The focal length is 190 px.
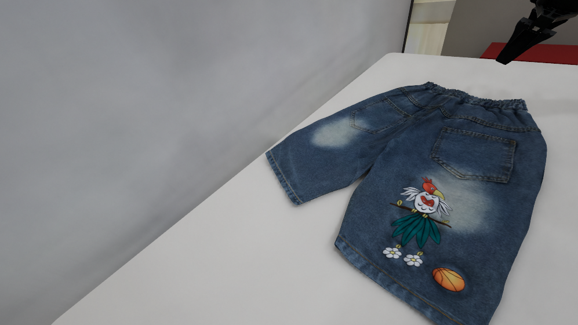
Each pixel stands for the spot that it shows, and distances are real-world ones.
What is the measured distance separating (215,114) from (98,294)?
0.39m

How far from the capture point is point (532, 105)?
1.462ft

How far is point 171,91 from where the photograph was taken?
351 mm

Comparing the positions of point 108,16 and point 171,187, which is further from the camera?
point 171,187

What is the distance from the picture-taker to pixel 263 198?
41.4 cm

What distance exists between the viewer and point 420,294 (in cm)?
25.1

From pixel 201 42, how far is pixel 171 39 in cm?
5.0

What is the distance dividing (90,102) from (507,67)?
1.00 meters

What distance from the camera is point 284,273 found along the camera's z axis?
305 millimetres

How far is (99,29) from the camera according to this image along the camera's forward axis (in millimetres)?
264

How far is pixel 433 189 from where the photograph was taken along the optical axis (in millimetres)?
340

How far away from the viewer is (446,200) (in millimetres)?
323

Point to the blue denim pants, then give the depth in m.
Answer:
(486, 187), 0.330 m

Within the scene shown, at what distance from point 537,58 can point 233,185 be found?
1.23 metres

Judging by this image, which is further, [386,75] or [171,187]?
[386,75]

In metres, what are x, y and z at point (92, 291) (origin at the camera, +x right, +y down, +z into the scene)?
(-0.346, 0.228, 0.348)

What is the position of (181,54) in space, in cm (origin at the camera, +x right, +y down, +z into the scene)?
(-18.6, -18.8, 33.9)
